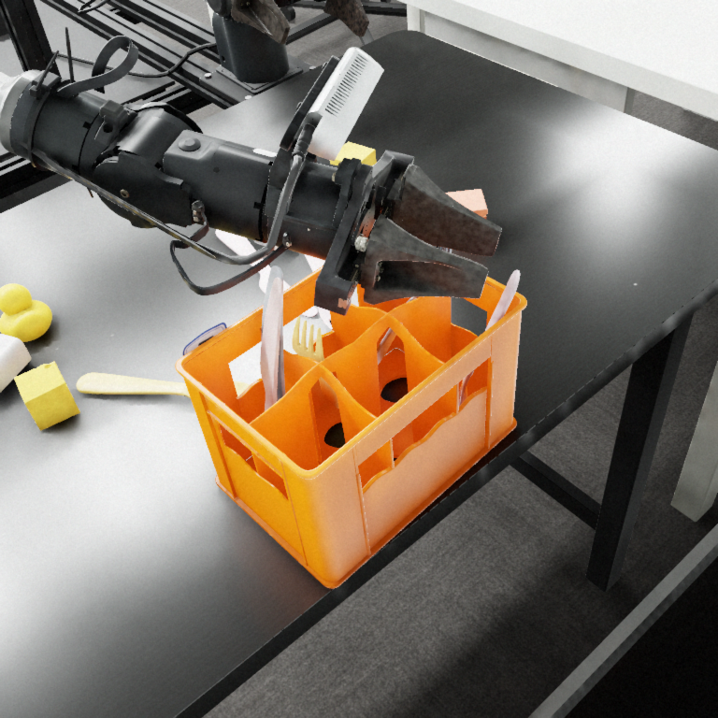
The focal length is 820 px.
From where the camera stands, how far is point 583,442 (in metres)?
1.519

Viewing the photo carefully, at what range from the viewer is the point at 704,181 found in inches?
32.57

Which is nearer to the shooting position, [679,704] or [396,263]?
[396,263]

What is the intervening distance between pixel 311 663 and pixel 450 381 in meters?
0.888

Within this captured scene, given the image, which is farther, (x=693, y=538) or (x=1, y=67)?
(x=693, y=538)

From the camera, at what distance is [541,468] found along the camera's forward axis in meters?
1.291

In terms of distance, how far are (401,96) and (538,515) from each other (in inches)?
30.23

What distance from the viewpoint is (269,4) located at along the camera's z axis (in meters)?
0.842

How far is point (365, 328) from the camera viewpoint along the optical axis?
0.577 meters

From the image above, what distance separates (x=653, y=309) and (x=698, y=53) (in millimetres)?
440

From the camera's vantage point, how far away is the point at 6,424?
672mm

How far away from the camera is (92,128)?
514 millimetres

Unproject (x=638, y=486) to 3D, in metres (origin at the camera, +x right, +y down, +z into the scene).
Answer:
(0.381, 0.174, 1.118)

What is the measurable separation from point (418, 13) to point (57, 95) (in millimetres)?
1769

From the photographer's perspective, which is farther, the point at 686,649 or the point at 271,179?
the point at 686,649

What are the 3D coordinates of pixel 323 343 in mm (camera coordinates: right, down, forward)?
(-26, -12, 612)

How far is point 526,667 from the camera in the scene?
4.047 ft
